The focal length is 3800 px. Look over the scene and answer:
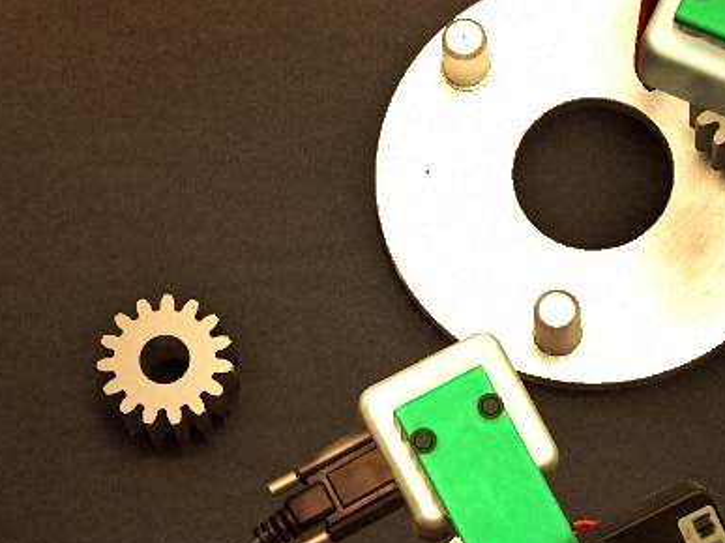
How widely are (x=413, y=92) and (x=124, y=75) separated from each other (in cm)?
9.4

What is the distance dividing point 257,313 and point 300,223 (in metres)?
0.03

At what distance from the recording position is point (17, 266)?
120.7cm

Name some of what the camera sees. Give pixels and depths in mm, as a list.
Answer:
- silver carrier (621, 332): 1178 mm

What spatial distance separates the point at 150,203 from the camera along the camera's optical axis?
47.64 inches

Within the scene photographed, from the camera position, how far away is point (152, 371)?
3.915 ft

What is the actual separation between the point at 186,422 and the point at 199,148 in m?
0.09

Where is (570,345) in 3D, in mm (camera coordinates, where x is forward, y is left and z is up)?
(1170, -64, -23)

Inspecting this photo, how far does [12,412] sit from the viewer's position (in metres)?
1.19

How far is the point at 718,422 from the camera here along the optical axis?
1176 millimetres

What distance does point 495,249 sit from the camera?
1.19m

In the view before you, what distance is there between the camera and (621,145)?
1205 mm

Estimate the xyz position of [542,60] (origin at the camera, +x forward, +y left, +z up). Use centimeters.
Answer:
(120.7, -5.7, 6.7)

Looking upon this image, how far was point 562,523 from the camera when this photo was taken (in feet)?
3.20

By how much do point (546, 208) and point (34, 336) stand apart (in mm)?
166
